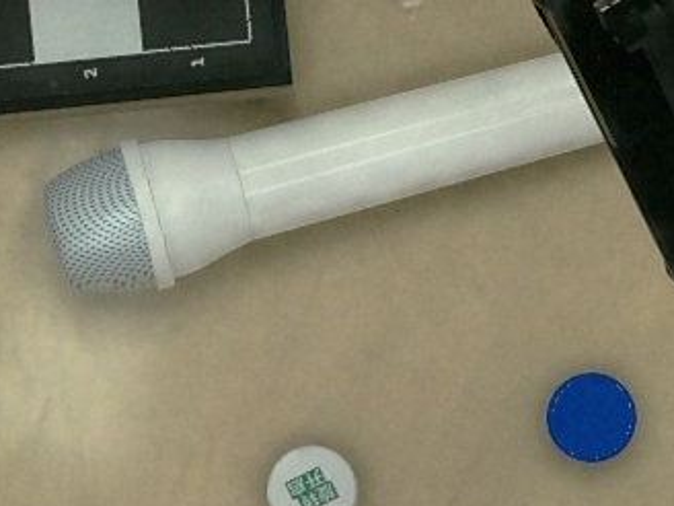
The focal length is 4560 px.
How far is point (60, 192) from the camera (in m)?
1.476
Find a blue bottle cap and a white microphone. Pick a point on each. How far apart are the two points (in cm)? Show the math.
Blue bottle cap: at (580, 435), depth ≈ 149.8 cm
White microphone: at (333, 167), depth ≈ 147.8 cm
Offset across the image ≈ 11.8 cm
Depth offset = 149.8 - 147.8 = 2.0 cm
Total distance = √(offset across the image² + depth offset²) = √(11.8² + 2.0²) = 12.0 cm
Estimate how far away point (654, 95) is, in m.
1.199
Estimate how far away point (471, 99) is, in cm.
148.3
